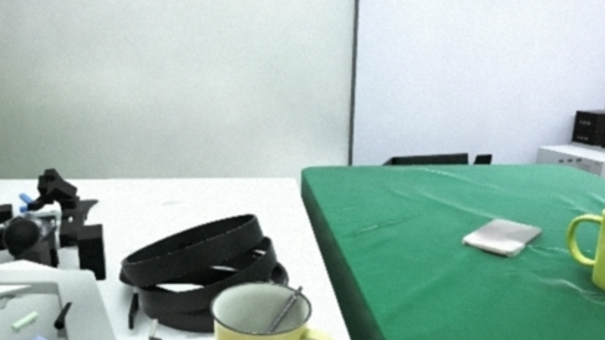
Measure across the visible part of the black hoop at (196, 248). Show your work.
Actual size ≈ 18.2 cm
Endpoints: (124, 273), (260, 226)
Apparent size = √((260 − 124)² + (273 − 226)²) = 144 px
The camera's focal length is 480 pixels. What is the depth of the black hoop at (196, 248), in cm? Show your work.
Depth = focal length × actual size / apparent size = 480 × 18.2 / 144 = 60.7 cm
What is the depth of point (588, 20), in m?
2.062
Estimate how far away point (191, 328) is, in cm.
56.9
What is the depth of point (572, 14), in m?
2.043
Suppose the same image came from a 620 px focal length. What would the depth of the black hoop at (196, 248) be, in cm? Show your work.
Depth = focal length × actual size / apparent size = 620 × 18.2 / 144 = 78.4 cm
